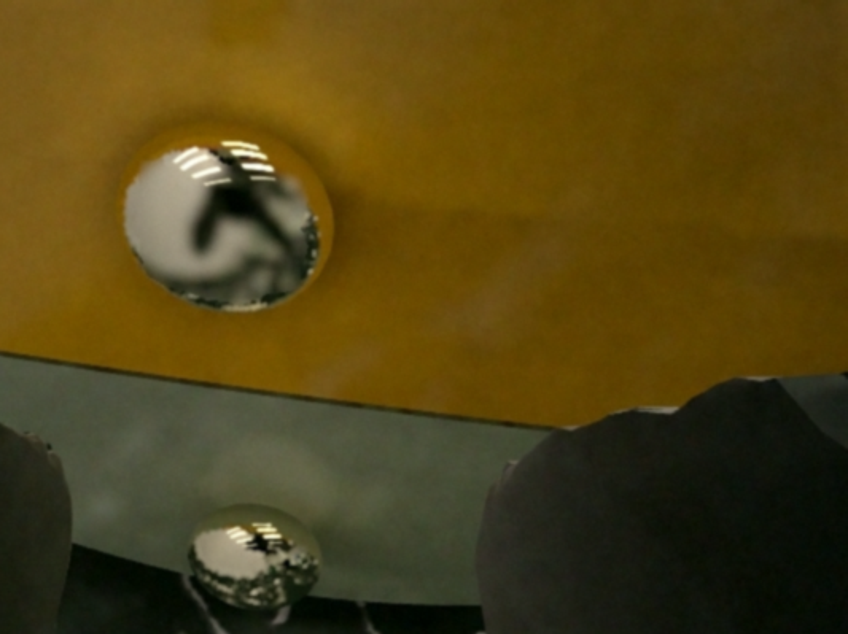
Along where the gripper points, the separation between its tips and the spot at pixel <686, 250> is 2.9cm.
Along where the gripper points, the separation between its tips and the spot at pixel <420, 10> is 2.5cm.
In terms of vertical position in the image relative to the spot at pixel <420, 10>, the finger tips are further down.
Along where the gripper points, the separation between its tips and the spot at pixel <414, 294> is 3.6cm.
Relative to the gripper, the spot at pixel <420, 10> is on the right.
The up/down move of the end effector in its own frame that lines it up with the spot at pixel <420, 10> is 2.9cm up.
